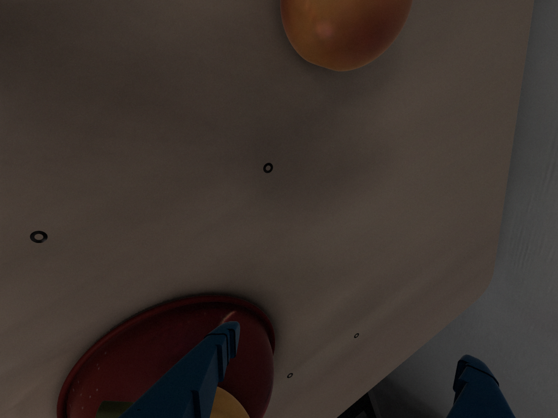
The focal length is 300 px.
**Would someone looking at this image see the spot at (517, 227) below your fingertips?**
No

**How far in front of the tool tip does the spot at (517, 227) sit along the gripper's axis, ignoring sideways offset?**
About 294 mm

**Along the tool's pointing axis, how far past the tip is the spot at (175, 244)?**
About 80 mm

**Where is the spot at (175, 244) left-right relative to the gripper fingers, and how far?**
Left: 68 mm

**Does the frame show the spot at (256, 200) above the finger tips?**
Yes

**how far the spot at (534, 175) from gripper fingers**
About 400 mm

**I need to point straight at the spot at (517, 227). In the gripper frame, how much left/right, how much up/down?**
Right: 332 mm / down: 69 mm

